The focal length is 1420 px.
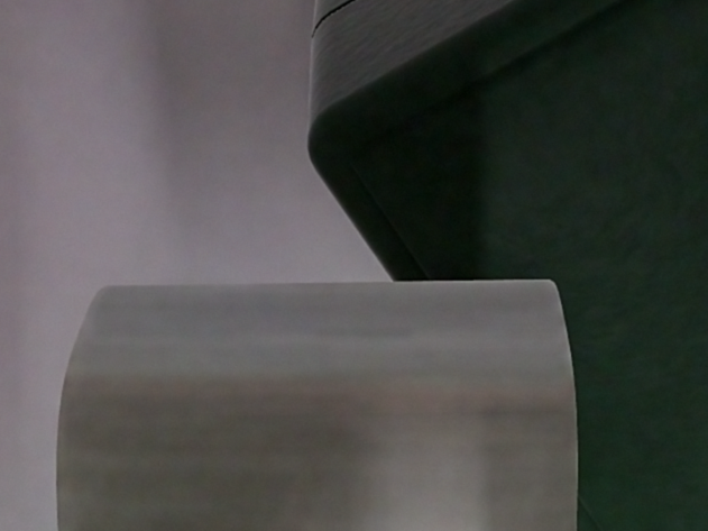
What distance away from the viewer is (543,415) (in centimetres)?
11.4

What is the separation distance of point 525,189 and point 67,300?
0.431 ft

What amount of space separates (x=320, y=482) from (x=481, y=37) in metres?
0.078

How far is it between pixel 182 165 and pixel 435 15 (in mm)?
94

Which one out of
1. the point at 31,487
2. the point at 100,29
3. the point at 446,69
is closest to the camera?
the point at 446,69

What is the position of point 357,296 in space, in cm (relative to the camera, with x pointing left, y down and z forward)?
(0.0, 0.3, 12.7)

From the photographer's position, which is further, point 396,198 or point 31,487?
point 31,487

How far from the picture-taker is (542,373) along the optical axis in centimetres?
11.6

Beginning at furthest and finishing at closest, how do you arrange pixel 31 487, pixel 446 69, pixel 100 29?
pixel 31 487 → pixel 100 29 → pixel 446 69

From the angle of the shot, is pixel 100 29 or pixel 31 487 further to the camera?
pixel 31 487

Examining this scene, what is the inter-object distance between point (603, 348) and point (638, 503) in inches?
1.12

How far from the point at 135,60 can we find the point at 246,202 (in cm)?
3.4

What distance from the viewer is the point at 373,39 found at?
19.3cm

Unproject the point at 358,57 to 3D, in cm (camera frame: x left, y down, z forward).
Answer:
(-0.1, -2.8, 19.1)

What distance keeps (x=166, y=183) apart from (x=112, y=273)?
23mm

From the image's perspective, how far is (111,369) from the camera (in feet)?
0.388

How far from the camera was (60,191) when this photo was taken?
0.272 metres

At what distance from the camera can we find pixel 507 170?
179 mm

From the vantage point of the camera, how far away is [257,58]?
25.9 centimetres

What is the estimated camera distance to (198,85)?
261 millimetres

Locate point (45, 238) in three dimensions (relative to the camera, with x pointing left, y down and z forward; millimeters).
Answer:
(60, -5, 277)

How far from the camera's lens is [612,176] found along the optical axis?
7.03 inches
